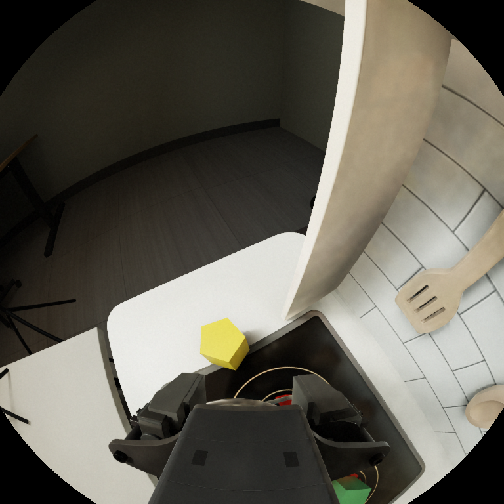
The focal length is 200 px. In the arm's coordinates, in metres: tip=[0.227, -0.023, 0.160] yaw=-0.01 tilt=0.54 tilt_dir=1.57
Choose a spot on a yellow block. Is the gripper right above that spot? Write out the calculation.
Yellow block: at (230, 354)
Spot straight below the gripper: (250, 386)
Offset right in the image: about -0.016 m
Offset up in the image: about 0.027 m
Image right, in the arm's axes = (cos(yaw), sin(yaw)) = (cos(-0.01), sin(-0.01)) = (1.000, -0.010)
Image up, in the arm's axes = (-sin(yaw), cos(yaw)) = (0.010, 1.000)
Move = offset right * image right + offset up * image up = -0.016 * (1.000, -0.010) + 0.027 * (0.010, 1.000) = (-0.016, 0.027) m
New position = tip + move = (0.227, -0.023) + (-0.016, 0.027) = (0.211, 0.004) m
Length of the move = sqrt((-0.016)^2 + 0.027^2) = 0.031 m
Lined up (within 0.02 m)? 0.031 >= 0.02, so no
